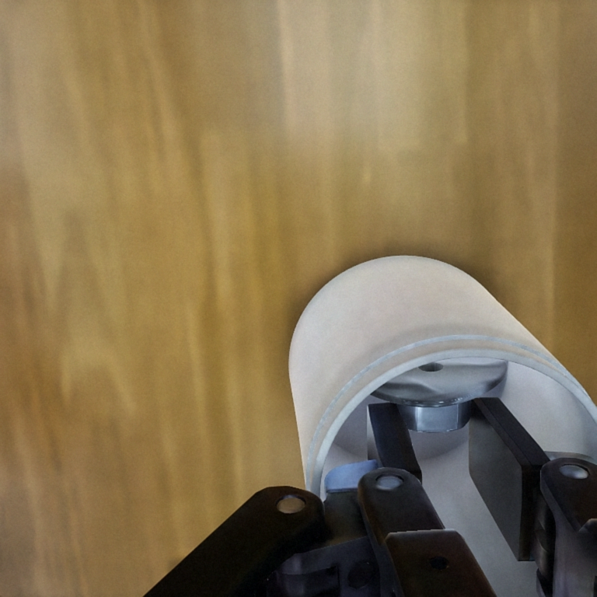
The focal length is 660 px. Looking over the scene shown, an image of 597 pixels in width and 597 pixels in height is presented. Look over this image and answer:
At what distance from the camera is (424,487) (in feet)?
0.67

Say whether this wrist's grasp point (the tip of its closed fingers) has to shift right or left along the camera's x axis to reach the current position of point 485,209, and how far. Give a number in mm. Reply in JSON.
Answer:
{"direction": "right", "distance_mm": 24}

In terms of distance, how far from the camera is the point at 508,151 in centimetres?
20.2

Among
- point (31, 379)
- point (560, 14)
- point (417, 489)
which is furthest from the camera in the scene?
point (31, 379)

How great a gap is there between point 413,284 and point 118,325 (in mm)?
98

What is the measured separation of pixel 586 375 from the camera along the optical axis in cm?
22.0

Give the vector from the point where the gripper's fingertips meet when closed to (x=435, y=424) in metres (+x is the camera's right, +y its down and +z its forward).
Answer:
(-0.001, -0.005, -0.010)

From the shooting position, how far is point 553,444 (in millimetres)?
170

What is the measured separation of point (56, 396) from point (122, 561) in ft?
0.21

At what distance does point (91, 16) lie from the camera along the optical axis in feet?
0.63

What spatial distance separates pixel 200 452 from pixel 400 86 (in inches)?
5.29

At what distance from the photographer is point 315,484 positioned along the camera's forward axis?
13.5 cm

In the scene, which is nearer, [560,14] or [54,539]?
[560,14]

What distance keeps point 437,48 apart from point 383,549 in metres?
0.15

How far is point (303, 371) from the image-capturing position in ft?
0.58

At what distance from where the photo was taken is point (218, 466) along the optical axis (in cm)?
22.7

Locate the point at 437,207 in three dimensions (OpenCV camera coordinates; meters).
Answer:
(0.043, -0.028, 0.206)

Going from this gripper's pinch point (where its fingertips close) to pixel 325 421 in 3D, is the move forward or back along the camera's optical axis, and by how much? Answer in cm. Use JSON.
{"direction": "back", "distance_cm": 2.9}

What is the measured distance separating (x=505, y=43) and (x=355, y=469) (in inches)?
5.26

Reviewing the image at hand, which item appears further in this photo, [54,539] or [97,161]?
[54,539]

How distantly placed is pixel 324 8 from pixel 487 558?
0.15 meters

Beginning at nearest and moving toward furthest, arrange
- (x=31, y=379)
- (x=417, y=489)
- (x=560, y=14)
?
(x=417, y=489) → (x=560, y=14) → (x=31, y=379)

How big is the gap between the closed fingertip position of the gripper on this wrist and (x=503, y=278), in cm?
6.8

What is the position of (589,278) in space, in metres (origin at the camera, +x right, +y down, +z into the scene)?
(0.093, -0.006, 0.212)

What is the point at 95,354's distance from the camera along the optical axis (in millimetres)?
217

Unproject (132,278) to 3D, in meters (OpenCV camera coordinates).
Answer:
(-0.053, -0.006, 0.211)
